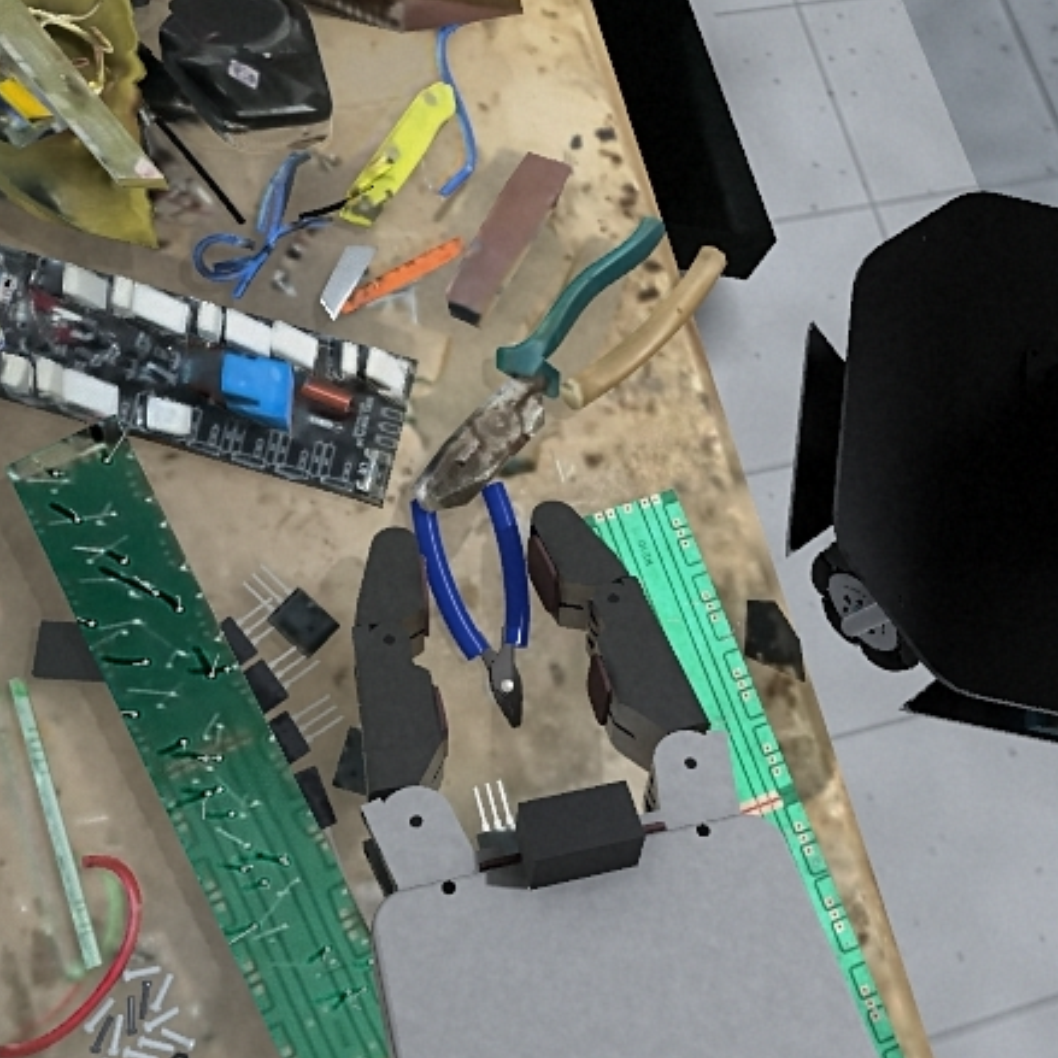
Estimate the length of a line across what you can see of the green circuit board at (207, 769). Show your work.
True size ~ 5.2 cm
Edge pixels: (158, 792), (274, 738)
Size in the image = sqrt((274 - 158)**2 + (792 - 738)**2) = 128 px
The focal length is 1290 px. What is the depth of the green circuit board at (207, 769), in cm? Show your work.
Distance = focal length * true size / size in the image = 1290 * 5.2 / 128 = 52.4 cm
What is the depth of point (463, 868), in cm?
46.2
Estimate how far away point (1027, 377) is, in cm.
124.2
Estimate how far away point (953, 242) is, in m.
1.296
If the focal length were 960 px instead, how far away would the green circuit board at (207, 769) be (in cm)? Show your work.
Distance = focal length * true size / size in the image = 960 * 5.2 / 128 = 39.0 cm
